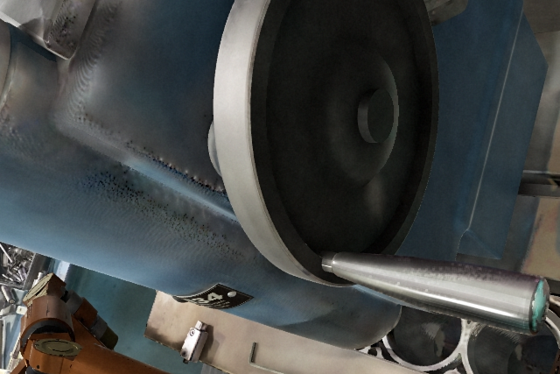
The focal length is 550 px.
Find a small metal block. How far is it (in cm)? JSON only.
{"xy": [195, 347], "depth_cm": 68.9}
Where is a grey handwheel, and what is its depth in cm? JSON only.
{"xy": [353, 141], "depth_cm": 24.7}
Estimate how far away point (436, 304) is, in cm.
20.8
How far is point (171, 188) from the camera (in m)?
0.267
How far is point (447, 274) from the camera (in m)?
0.205
